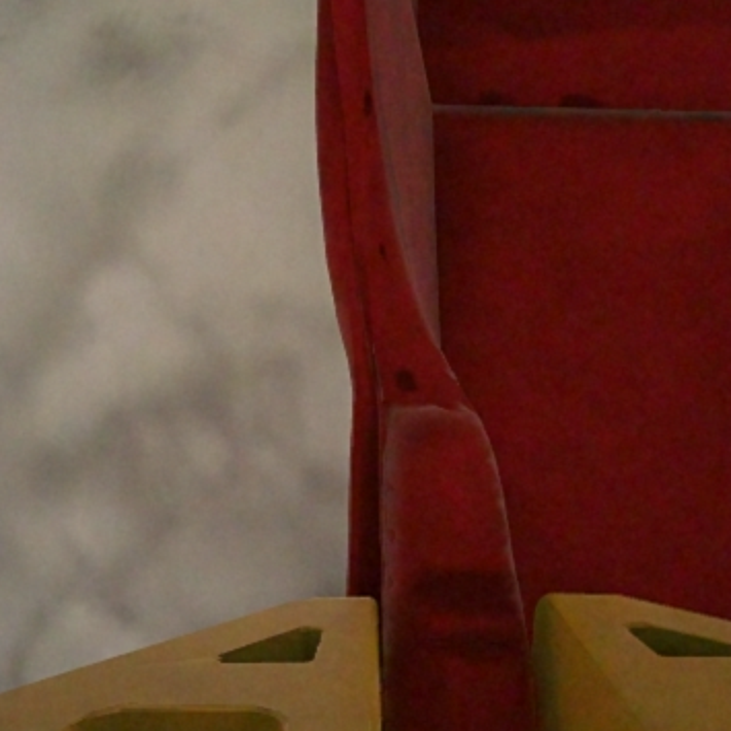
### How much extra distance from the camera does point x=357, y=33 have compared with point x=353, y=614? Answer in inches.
approx. 1.4 inches

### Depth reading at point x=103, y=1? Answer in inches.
approx. 8.7 inches

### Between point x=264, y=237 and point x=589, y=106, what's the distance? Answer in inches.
approx. 2.5 inches

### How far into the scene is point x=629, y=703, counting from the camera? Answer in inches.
approx. 2.3 inches

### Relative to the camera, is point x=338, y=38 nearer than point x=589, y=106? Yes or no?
yes

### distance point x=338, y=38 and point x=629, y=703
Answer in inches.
approx. 2.8 inches

